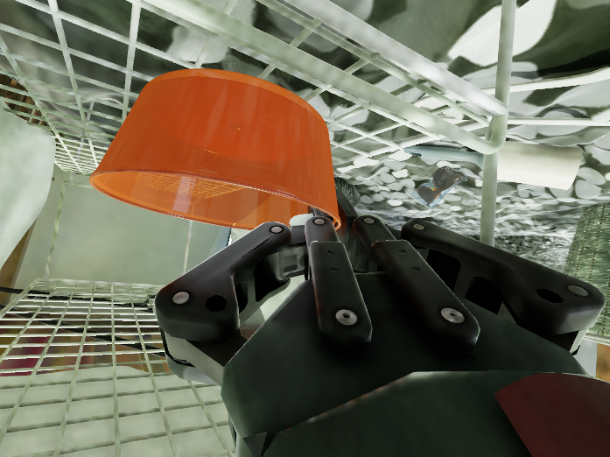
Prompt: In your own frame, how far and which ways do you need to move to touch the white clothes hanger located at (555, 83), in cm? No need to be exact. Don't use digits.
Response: right by twenty-four centimetres, up by five centimetres, forward by fifteen centimetres

